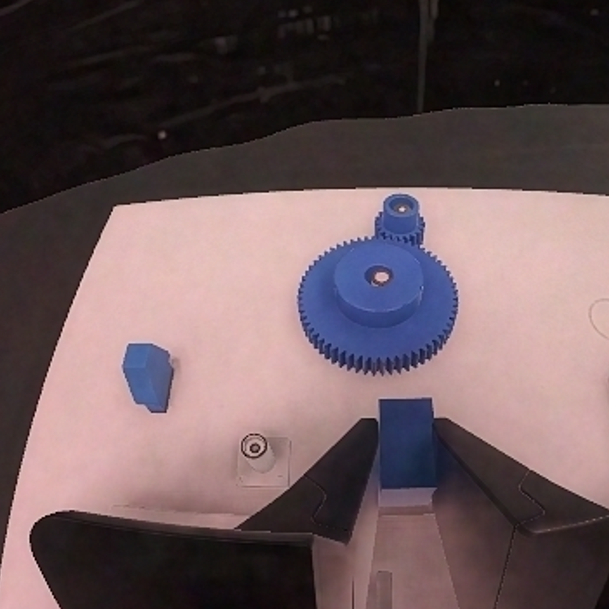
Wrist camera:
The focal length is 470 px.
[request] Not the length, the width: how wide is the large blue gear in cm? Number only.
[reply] 6
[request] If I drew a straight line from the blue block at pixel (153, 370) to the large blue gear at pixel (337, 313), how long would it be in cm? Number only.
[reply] 7
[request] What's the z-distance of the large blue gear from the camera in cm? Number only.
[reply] 18
